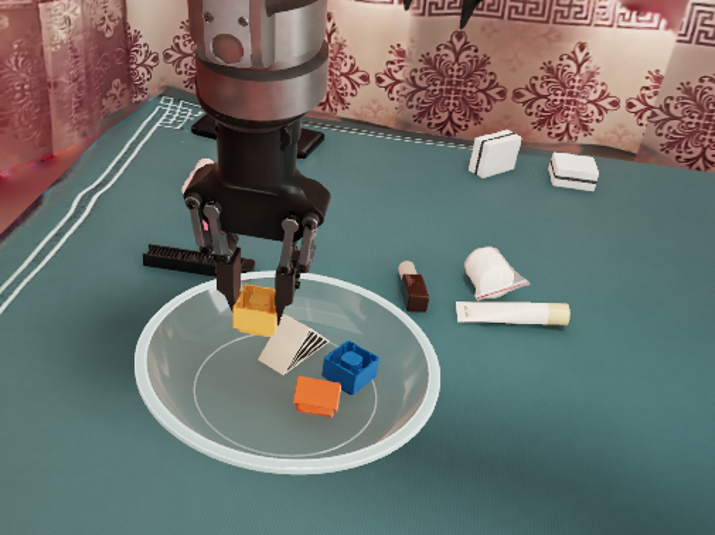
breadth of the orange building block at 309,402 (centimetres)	3
